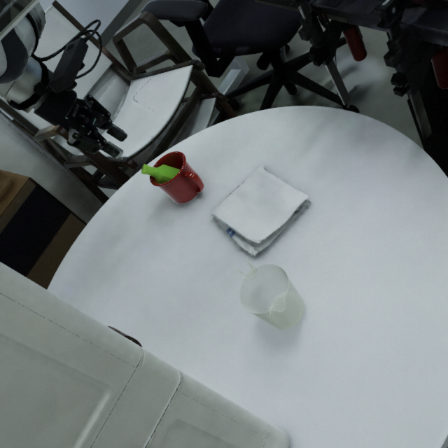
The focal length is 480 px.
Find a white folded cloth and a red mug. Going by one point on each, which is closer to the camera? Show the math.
White folded cloth: pixel (260, 218), depth ≈ 88.9 cm
Red mug: pixel (192, 185), depth ≈ 102.9 cm
Compare the depths: 88.9 < 102.9
Answer: white folded cloth
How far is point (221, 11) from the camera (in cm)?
200.1
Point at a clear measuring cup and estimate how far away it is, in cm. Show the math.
Location: (276, 289)
Opposite edges: (244, 308), (289, 280)
Apparent size = sqrt((289 - 244)^2 + (308 - 280)^2) = 53 px
Physical size ≈ 8.1 cm
Distance = focal length * physical size / apparent size = 480 * 8.1 / 53 = 73.4 cm
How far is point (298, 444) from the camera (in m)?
0.65
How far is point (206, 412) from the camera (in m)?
0.51
